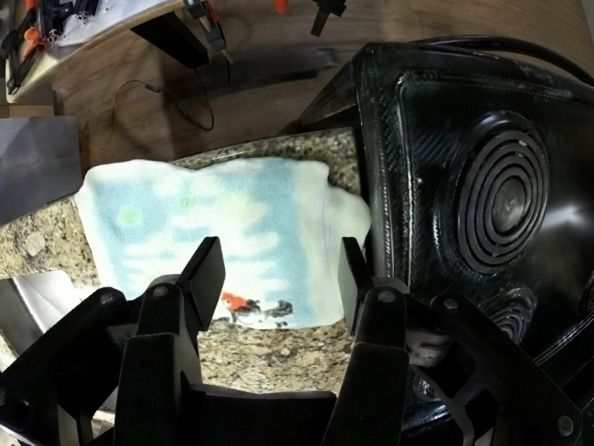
Input: I'd like to know which is nearer the camera: the spot at column 366, row 316 or the spot at column 96, row 149.
Output: the spot at column 366, row 316
Input: Under 10 cm from the camera, the stove coil at column 507, row 200? (yes/no)
Output: no
Input: Estimate the true distance between the stove coil at column 507, row 200 and the spot at column 96, row 149. In centimetres, please.
Output: approximately 147 cm
Input: Is it the case that the spot at column 503, row 232 is closer to the camera than the spot at column 346, row 300? (yes/no)
Output: no
